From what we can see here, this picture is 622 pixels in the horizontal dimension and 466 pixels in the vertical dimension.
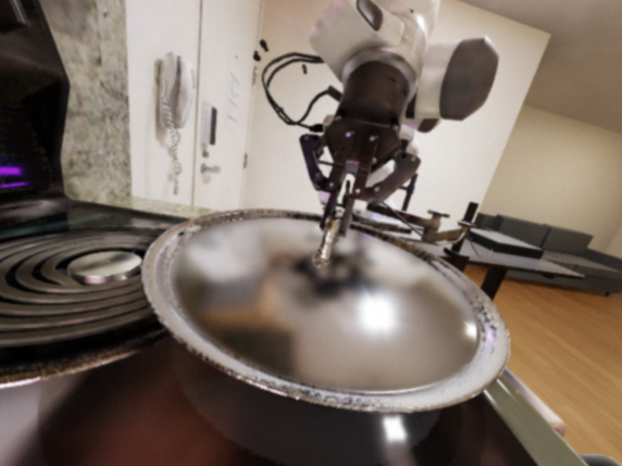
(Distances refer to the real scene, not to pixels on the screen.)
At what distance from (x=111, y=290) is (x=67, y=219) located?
0.212 metres

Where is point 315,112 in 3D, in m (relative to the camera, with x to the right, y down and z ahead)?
(0.057, -1.023, 1.901)

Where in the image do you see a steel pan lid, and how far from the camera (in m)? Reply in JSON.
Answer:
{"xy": [362, 322], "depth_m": 0.144}

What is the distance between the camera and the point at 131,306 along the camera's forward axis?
0.172 m

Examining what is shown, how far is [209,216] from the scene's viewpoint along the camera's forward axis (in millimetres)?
280

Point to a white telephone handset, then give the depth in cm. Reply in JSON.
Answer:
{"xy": [183, 101], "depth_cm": 70.5}

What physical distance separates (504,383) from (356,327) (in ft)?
0.440

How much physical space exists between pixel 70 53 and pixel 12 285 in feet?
1.458

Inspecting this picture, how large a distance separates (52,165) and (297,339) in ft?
1.476

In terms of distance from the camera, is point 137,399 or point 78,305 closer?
point 137,399

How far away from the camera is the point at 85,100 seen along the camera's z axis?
46.2cm

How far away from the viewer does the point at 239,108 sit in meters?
1.536

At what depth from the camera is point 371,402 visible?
0.314 feet

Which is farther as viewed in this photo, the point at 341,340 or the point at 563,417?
the point at 563,417

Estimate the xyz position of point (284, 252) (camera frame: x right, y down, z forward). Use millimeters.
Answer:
(-22, 18, 204)

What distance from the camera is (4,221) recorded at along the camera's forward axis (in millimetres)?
275

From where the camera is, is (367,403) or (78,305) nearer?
(367,403)

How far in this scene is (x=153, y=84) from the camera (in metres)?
0.675

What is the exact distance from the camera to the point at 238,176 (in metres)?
1.823
